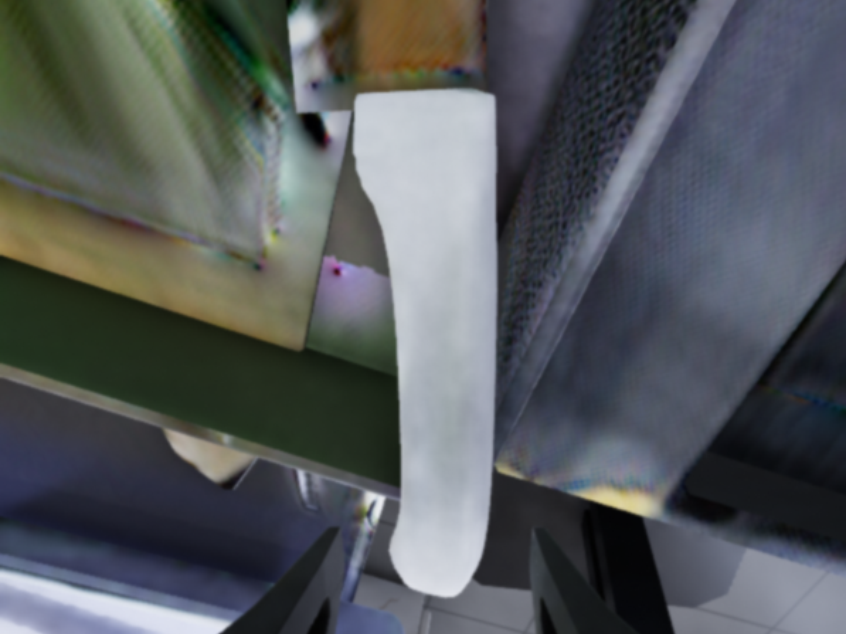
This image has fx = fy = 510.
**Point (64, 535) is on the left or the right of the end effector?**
left

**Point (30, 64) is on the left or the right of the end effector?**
left

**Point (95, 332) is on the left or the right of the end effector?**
left

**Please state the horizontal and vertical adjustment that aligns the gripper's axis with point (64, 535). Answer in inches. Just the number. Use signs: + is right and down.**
(-7.5, +3.9)

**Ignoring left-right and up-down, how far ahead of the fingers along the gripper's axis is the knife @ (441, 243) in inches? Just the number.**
0.5

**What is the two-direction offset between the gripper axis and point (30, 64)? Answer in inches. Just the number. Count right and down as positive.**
(-4.6, -4.5)

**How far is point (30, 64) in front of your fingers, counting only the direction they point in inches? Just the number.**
2.5

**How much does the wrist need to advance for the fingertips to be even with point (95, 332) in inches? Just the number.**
2.2

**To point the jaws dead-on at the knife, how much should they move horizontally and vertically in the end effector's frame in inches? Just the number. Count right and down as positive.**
(+0.1, -2.9)

